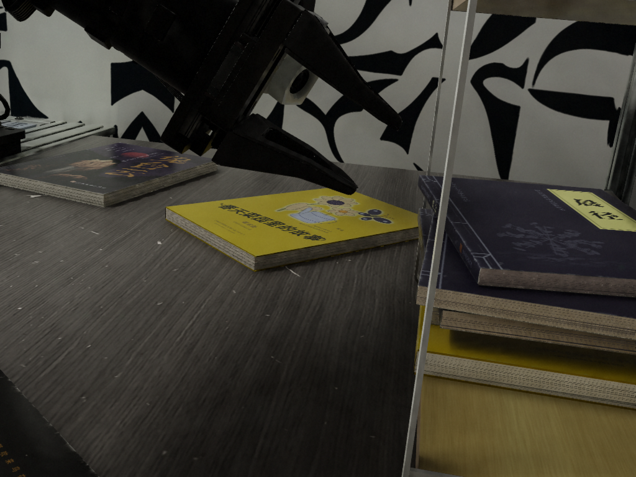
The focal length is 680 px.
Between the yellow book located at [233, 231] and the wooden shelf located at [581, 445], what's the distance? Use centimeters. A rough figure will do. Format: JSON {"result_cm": 35}
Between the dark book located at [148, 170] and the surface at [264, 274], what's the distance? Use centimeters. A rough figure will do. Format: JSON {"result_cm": 29}
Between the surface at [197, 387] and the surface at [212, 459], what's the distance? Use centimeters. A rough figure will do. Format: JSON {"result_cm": 6}
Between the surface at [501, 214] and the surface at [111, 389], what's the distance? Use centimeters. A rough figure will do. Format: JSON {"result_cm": 23}
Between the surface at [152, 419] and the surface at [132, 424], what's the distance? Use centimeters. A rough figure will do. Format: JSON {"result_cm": 1}
